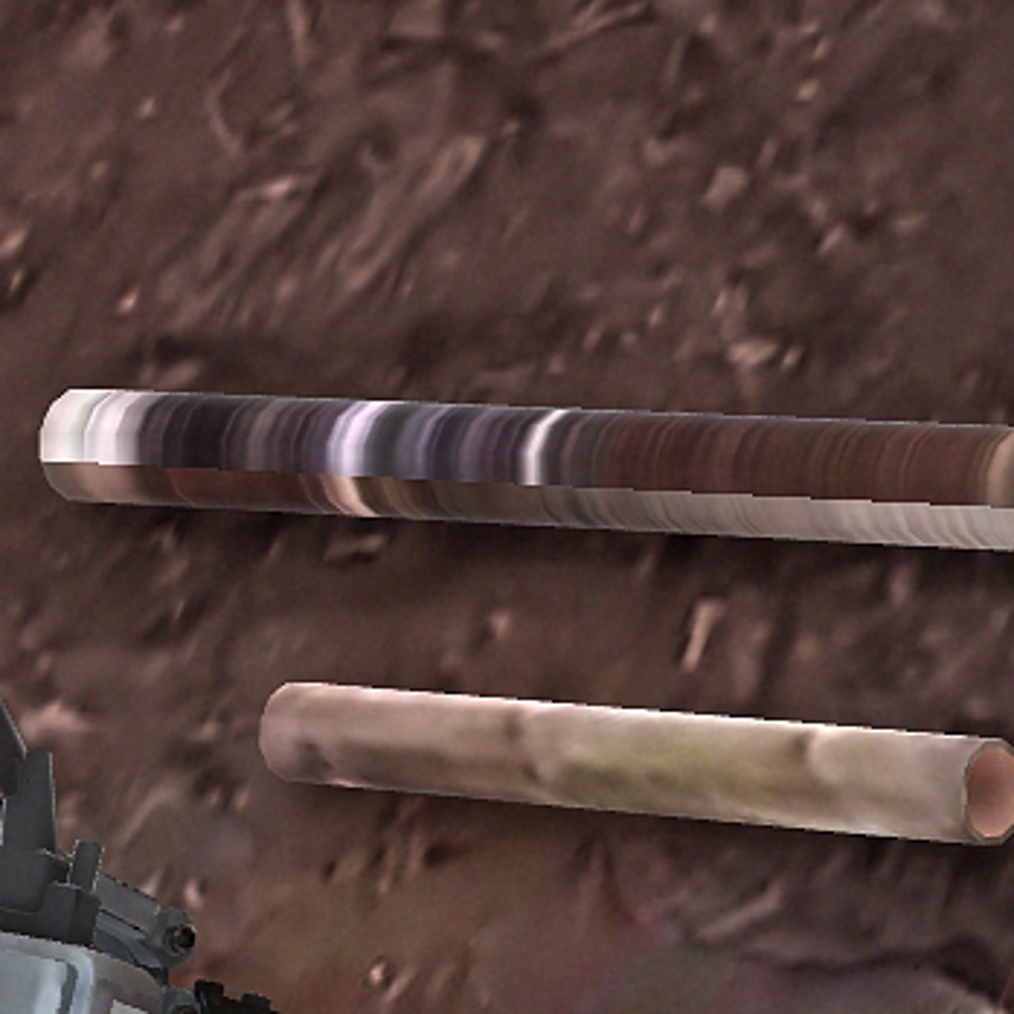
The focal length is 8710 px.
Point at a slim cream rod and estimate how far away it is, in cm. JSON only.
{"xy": [716, 774], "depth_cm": 152.3}
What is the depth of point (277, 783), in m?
1.62
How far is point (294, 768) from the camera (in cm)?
159.6
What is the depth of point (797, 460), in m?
1.54
